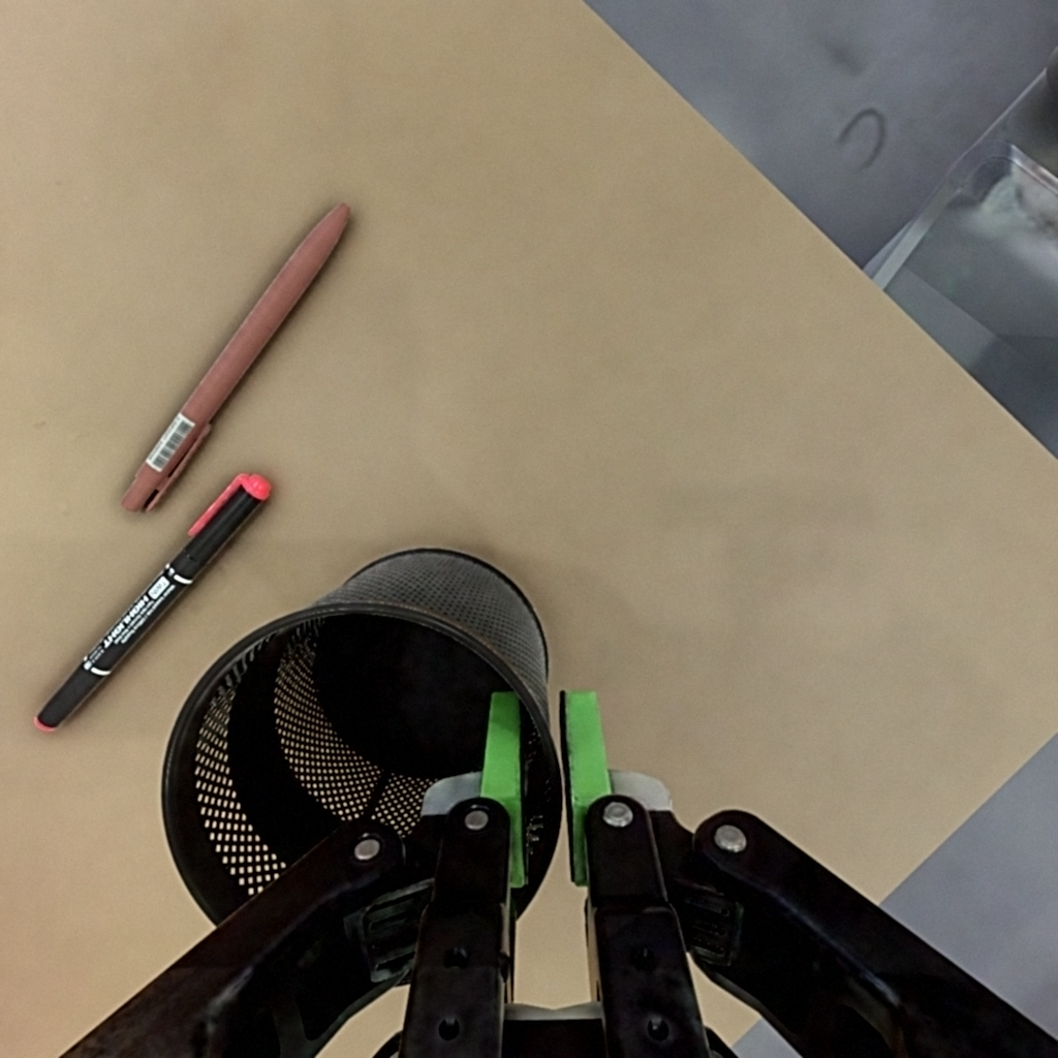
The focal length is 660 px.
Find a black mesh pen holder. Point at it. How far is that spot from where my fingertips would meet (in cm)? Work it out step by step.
Where the fingertips would meet: at (545, 728), depth ≈ 16.2 cm
Black mesh pen holder: at (474, 636), depth ≈ 13.2 cm
Ahead = object depth - fingertip depth = 13.2 - 16.2 = -3.0 cm
Right of the fingertips ≈ -1.5 cm
Down from the fingertips ≈ -2.7 cm
Distance = √(ahead² + right² + down²) = √((-3.0)² + (-1.5)² + (-2.7)²) = 4.3 cm
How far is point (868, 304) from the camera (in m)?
0.249
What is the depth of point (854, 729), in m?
0.263
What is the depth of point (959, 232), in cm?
96.7
